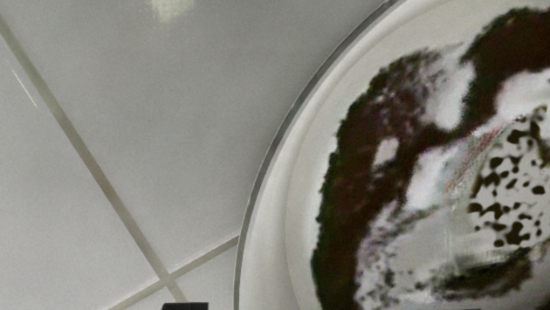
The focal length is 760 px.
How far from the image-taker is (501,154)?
20.2cm

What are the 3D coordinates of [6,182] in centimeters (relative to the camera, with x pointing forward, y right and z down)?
(20.1, -7.3, 0.7)

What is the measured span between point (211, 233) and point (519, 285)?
0.085 meters

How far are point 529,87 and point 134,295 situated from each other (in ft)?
0.392

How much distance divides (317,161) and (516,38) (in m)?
0.056

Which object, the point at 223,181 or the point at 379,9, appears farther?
the point at 223,181

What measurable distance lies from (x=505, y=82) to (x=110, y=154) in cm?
10.4

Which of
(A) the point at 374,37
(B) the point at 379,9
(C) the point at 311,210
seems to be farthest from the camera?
(C) the point at 311,210

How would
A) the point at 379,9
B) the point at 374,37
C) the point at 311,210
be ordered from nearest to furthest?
the point at 379,9 → the point at 374,37 → the point at 311,210

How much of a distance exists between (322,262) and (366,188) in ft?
0.073

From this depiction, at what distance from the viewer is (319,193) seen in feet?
0.636

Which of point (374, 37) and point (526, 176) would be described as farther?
point (526, 176)

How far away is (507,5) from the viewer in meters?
0.183

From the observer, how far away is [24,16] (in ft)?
0.627

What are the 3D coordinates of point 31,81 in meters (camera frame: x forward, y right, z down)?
(0.196, -0.064, -0.019)

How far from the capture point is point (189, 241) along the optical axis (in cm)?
21.0

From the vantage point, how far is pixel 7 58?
193 millimetres

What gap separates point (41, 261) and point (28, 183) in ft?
0.075

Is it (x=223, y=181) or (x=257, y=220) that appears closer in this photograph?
(x=257, y=220)

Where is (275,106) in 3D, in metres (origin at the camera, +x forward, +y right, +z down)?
(0.203, 0.000, -0.013)

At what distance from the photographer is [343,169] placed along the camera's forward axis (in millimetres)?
194

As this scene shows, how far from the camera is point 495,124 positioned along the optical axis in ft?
0.654

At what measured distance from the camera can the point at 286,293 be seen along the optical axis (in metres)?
0.187
